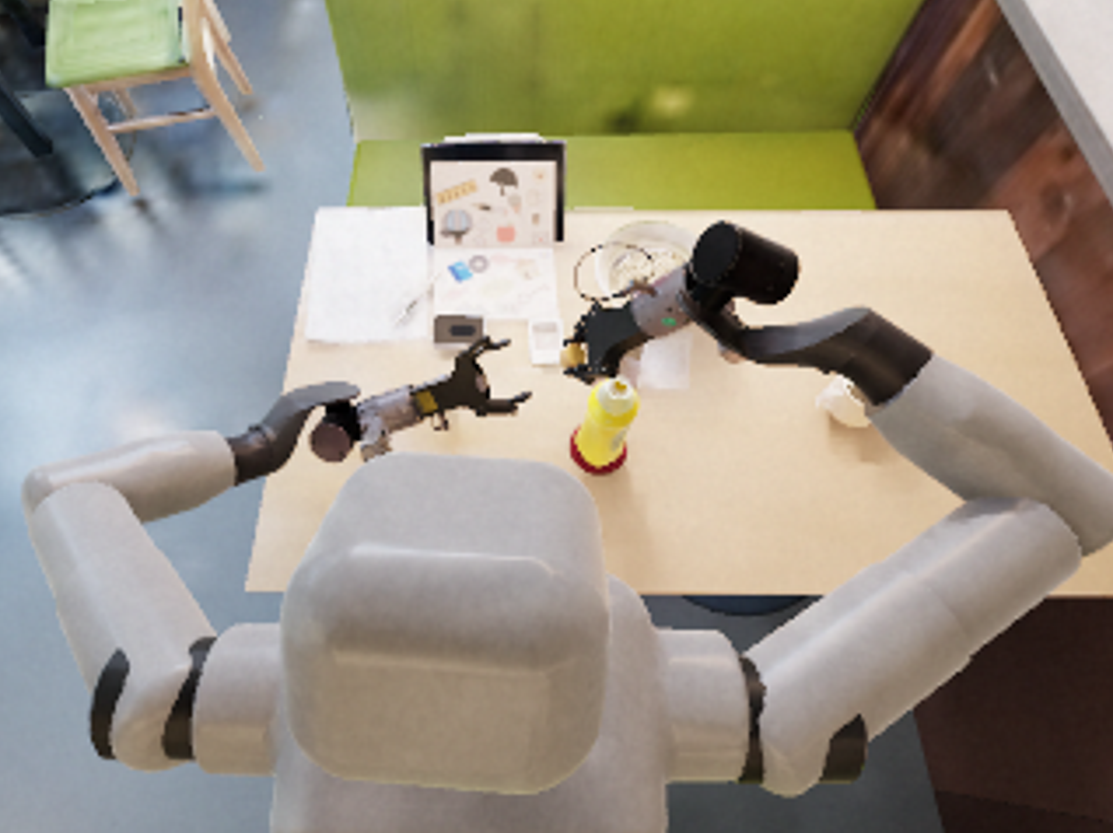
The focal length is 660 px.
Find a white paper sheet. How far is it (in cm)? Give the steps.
Pixel: (362, 246)
Edges: (311, 274), (427, 274)
Size in the image = 427 − 311 = 116 px
Actual size ≈ 20.7 cm
Distance = focal length × actual size ÷ size in the image = 660 × 20.7 ÷ 116 = 117.8 cm
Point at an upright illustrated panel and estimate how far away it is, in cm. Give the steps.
Pixel: (470, 190)
Edges: (434, 204), (553, 204)
Size in the image = 553 − 434 = 119 px
Actual size ≈ 21.2 cm
Distance = focal length × actual size ÷ size in the image = 660 × 21.2 ÷ 119 = 117.6 cm
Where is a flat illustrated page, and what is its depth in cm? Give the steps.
Pixel: (519, 292)
Edges: (434, 283), (555, 283)
Size in the image = 555 − 434 = 121 px
Actual size ≈ 21.6 cm
Distance = focal length × actual size ÷ size in the image = 660 × 21.6 ÷ 121 = 117.8 cm
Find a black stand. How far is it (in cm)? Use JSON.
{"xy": [449, 145], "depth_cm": 113.6}
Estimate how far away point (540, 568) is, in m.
0.280
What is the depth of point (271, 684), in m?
0.446
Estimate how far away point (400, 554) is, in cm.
28.3
